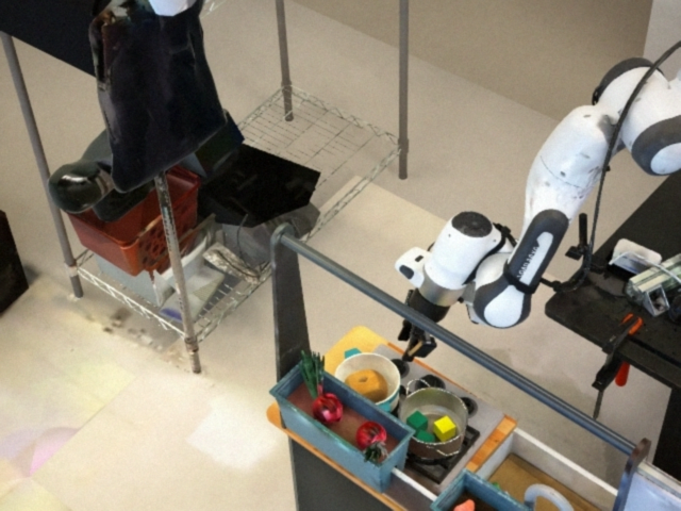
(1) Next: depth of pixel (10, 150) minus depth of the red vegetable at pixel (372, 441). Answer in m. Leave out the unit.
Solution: 1.64
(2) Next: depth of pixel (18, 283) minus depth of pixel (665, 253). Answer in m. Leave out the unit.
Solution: 0.92
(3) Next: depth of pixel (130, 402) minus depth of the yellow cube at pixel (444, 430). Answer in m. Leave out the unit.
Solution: 0.86
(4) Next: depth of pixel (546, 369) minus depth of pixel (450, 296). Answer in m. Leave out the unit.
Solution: 0.93
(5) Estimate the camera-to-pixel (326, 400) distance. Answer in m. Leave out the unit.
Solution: 2.24
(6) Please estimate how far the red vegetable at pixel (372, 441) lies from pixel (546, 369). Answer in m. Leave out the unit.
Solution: 1.12
